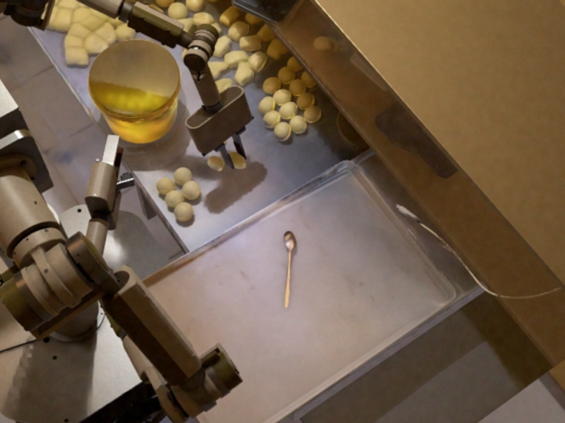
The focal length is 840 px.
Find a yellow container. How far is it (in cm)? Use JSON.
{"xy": [120, 79], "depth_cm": 196.4}
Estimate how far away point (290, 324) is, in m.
1.78
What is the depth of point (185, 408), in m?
1.45
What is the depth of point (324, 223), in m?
1.88
